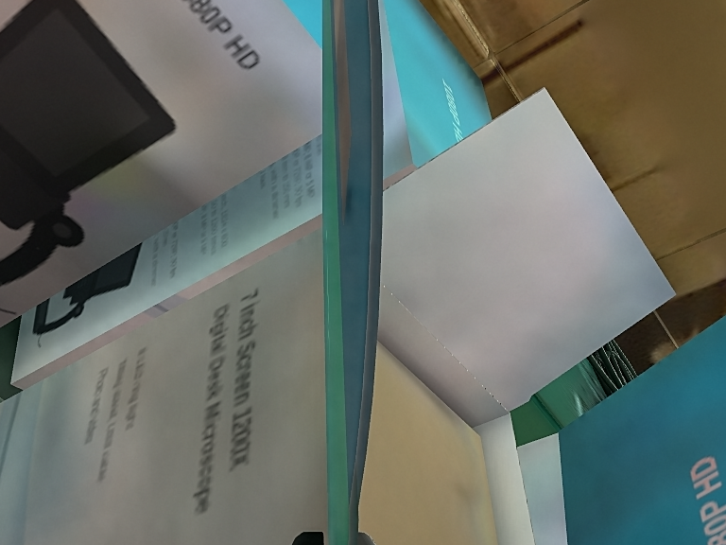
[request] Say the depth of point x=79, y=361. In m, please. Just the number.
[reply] 0.268
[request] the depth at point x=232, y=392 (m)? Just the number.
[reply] 0.214
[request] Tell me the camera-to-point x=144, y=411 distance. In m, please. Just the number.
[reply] 0.232
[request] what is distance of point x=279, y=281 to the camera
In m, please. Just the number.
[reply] 0.230
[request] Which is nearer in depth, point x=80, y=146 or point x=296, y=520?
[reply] point x=296, y=520
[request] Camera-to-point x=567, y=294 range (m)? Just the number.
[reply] 0.265
